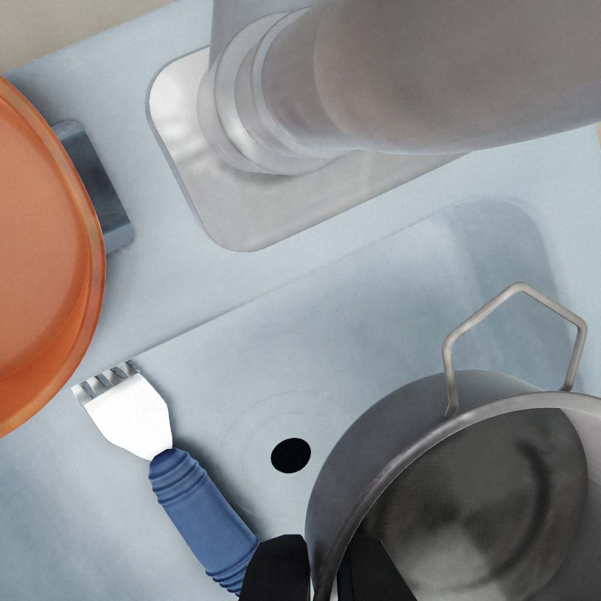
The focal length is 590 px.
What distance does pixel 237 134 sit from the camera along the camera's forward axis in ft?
0.353

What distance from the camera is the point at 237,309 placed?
0.225m

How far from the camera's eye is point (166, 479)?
0.221 metres

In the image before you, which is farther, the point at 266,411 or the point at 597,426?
the point at 266,411

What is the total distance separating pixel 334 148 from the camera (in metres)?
0.081

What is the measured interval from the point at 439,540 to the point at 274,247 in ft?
0.306

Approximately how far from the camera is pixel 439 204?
0.569 ft

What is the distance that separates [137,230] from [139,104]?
0.032 m

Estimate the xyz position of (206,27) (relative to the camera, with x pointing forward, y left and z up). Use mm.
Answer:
(147, 24, 68)

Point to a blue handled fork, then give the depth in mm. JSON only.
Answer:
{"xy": [172, 476], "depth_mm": 221}

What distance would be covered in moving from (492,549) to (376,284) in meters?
0.106

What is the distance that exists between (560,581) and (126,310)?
14.9cm

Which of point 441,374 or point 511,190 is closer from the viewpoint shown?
point 441,374

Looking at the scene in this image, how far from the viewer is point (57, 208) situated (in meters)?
0.147

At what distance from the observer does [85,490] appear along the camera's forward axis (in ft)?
0.756

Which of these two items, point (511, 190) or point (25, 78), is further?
point (511, 190)

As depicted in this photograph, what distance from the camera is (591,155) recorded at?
180 millimetres

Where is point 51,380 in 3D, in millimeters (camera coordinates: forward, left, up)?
(128, 55, -18)
